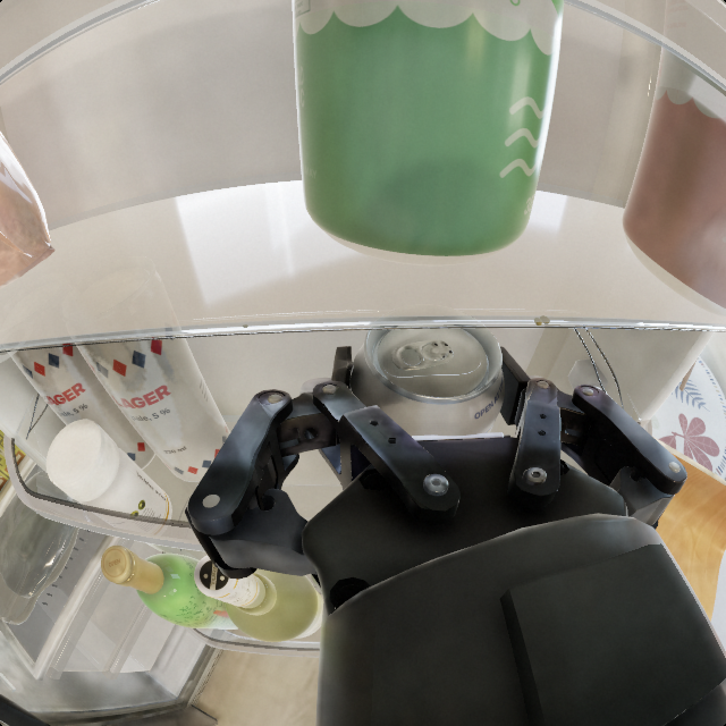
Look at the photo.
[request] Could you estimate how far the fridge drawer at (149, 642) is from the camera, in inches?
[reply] 21.8in
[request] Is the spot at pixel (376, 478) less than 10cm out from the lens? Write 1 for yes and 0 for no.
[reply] 1
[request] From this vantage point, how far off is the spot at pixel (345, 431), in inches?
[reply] 3.9in
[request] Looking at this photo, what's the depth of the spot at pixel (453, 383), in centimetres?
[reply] 12.6cm
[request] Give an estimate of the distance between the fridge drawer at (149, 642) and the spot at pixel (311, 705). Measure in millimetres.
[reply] 469mm
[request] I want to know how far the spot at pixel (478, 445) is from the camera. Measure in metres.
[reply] 0.095m
